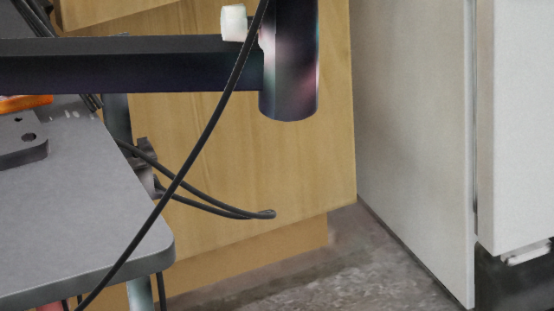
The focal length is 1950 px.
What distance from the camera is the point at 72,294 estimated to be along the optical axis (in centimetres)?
122.1

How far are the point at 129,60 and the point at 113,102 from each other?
0.456 m

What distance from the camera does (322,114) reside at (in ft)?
7.389

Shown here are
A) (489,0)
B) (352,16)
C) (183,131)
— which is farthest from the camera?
(352,16)

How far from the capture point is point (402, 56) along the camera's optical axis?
228.5 cm

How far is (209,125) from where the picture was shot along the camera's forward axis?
91.0cm

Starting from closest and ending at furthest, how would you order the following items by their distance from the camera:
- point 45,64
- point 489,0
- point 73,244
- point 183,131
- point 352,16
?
1. point 45,64
2. point 73,244
3. point 489,0
4. point 183,131
5. point 352,16

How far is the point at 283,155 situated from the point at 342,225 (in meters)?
0.267

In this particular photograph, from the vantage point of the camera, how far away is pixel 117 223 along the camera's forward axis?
125.8 centimetres

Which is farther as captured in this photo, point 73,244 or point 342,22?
point 342,22

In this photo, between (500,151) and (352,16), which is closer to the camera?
(500,151)

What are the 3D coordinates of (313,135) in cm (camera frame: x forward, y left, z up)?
(226.2, -4.3, 2.4)

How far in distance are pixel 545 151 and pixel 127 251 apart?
4.130 ft

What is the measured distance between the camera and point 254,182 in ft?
7.410

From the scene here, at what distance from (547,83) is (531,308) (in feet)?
1.068

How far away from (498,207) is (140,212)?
0.976 m

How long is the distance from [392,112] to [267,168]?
0.193 meters

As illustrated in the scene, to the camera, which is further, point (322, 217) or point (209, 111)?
point (322, 217)

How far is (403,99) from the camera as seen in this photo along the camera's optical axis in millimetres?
2317

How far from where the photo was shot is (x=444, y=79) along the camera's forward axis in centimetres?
219.7

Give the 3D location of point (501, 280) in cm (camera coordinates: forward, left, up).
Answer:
(227.2, -26.2, -14.6)

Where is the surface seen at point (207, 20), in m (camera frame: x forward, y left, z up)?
(2.115, 0.076, 0.147)

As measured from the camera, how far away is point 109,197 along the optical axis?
4.210 feet
